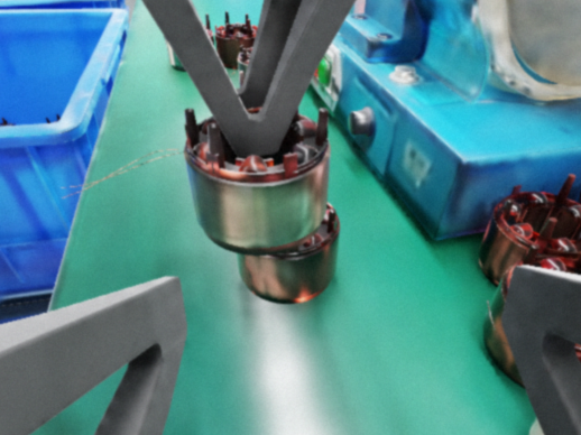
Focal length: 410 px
Question: Determine the vertical component, in the gripper camera image, of the spot at <535, 126>'s offset from the gripper's pointing line. Report lengths in millimetres. Use signs: + is up.
Answer: 10

Question: How far does the copper wound stator at pixel <240, 207> sit from the gripper fingertips? Report lengths in millimetres.
Answer: 54

Question: Suppose you drive the end effector forward by 80 mm. Would you still come up short of the spot at <535, 126>?
Answer: yes

